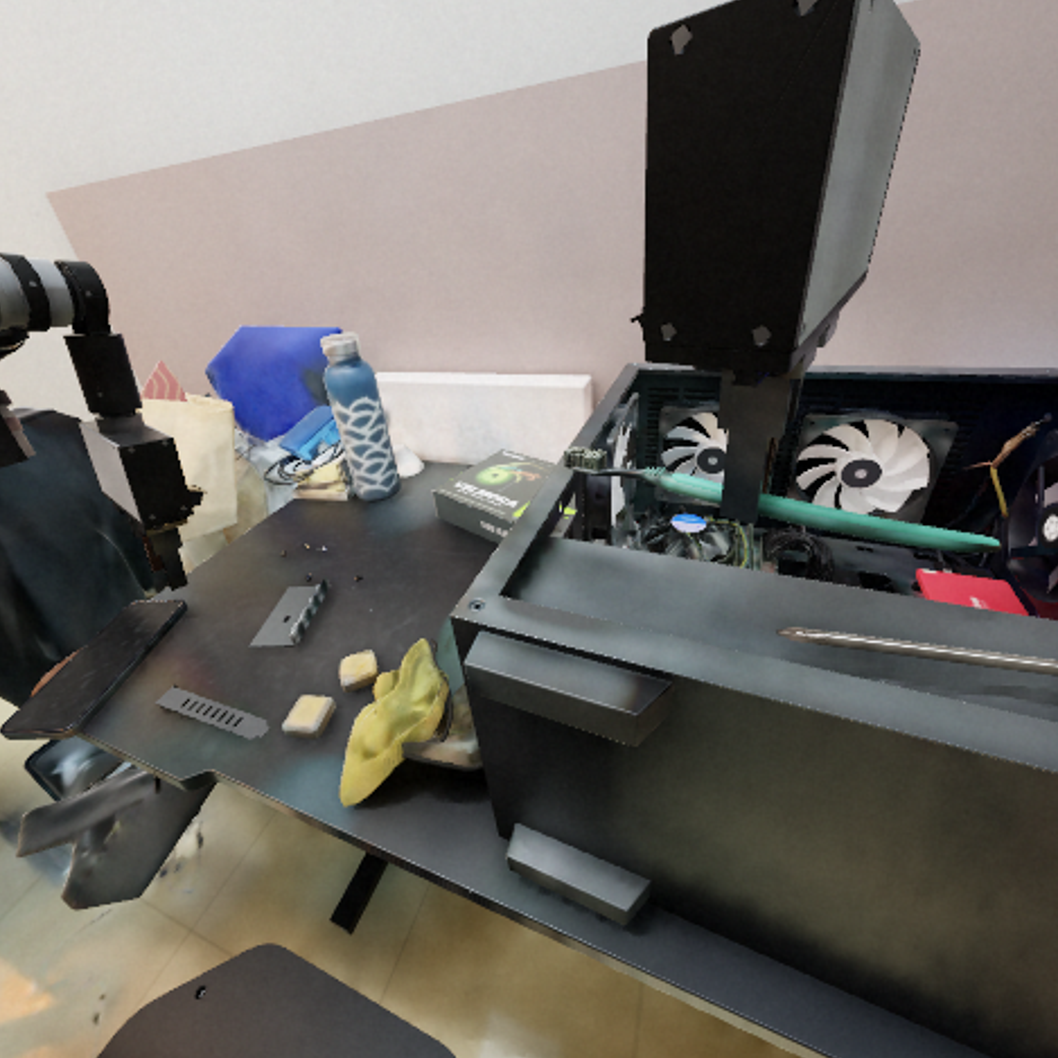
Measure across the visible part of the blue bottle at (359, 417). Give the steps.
Real size ≈ 22.3 cm
Edge pixels: (343, 354), (380, 500)
Apparent size = √((380 − 343)² + (500 − 354)²) = 151 px
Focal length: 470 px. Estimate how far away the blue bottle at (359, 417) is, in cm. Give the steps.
Depth = focal length × real size ÷ apparent size = 470 × 22.3 ÷ 151 = 69.4 cm
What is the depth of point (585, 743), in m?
0.227
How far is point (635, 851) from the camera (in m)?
0.260
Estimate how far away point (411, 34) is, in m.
0.589
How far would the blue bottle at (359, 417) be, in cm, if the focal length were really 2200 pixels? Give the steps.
Depth = focal length × real size ÷ apparent size = 2200 × 22.3 ÷ 151 = 324.9 cm
